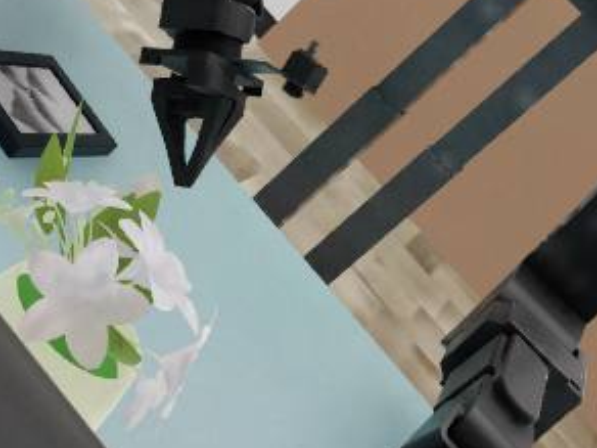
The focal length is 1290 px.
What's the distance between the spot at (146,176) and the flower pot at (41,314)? 14.3 cm
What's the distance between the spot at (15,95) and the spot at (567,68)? 64.0 cm
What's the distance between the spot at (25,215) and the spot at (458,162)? 80.9 cm
